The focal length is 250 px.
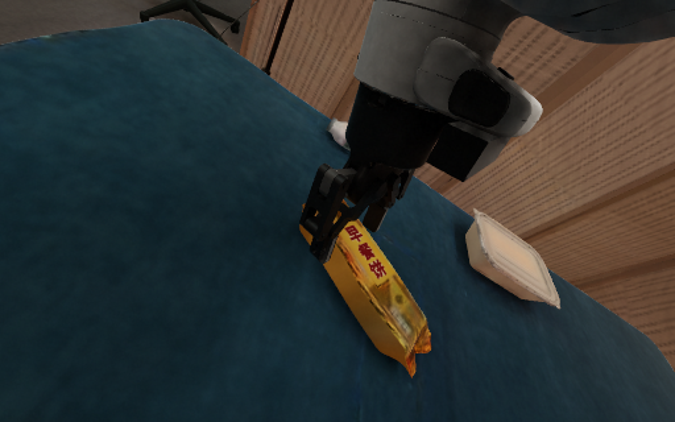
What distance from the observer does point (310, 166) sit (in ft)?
1.232

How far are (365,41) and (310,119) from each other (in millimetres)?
289

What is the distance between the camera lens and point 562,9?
0.089 m

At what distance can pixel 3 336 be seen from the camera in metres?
0.150

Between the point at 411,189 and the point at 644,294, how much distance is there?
1.313 metres

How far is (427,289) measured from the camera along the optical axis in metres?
0.357

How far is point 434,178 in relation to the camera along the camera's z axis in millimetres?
935

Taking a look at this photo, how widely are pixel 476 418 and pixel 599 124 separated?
87.7 centimetres

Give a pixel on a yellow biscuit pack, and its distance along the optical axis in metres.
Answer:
(401, 332), 0.242 metres

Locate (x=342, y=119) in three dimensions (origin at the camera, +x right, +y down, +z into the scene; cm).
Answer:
(1.9, -38.7, 105.2)

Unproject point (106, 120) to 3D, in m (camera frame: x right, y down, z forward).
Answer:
(-0.237, -0.092, 0.255)

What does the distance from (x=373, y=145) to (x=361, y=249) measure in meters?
0.127

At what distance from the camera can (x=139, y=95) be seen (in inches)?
11.49

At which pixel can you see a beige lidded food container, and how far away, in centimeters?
(479, 264), 42.9 centimeters

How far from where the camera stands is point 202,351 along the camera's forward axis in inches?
7.59

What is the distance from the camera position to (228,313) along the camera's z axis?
21.6 centimetres

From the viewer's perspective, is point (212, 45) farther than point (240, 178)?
Yes

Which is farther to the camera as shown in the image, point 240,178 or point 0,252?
point 240,178

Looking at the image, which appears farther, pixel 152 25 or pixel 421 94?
pixel 152 25
